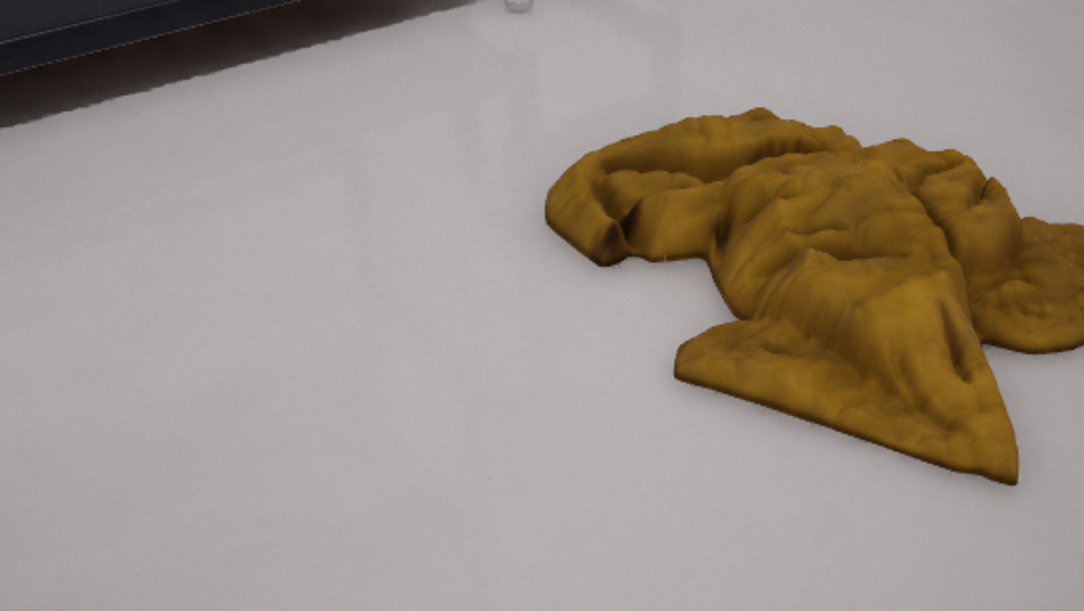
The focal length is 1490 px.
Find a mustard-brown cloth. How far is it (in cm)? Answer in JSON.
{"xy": [802, 273], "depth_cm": 38.3}
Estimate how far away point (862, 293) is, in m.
0.377
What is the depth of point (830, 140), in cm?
45.9
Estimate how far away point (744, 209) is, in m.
0.417
